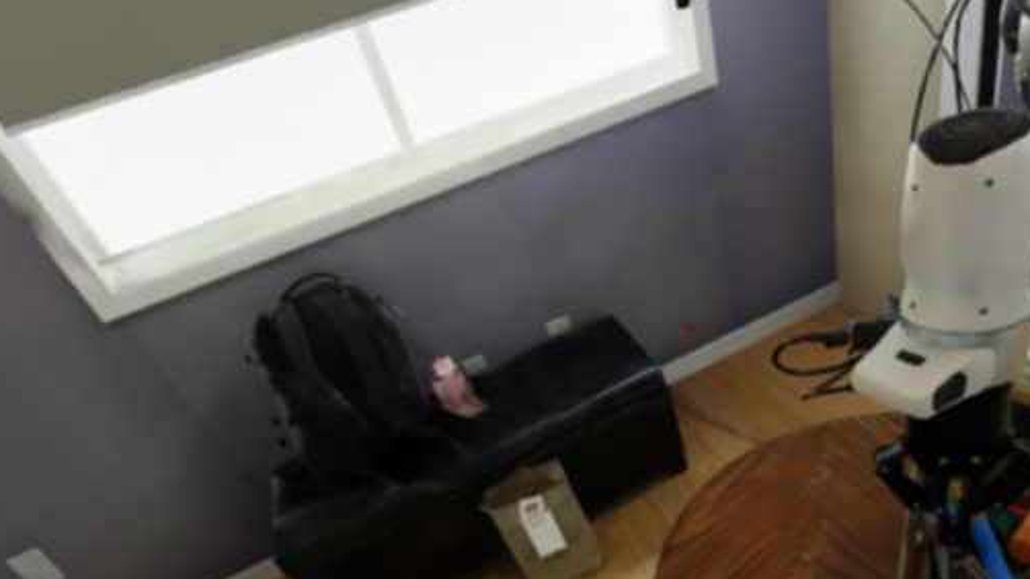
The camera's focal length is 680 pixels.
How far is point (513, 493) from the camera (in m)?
1.852
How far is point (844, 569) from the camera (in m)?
0.731
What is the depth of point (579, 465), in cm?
204.4
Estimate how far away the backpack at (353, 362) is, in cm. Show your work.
Actual span: about 38.6 cm
Opposite edges: (279, 405), (402, 335)
Apparent span = sqrt((402 - 279)^2 + (405 - 335)^2) = 142 px
Distance = focal length * actual span / apparent span = 680 * 38.6 / 142 = 184.8 cm
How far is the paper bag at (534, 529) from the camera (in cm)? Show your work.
Actual span: about 22.3 cm
Opposite edges: (507, 543), (579, 507)
Apparent span = sqrt((579 - 507)^2 + (543 - 507)^2) = 80 px
Distance = focal length * actual span / apparent span = 680 * 22.3 / 80 = 189.6 cm
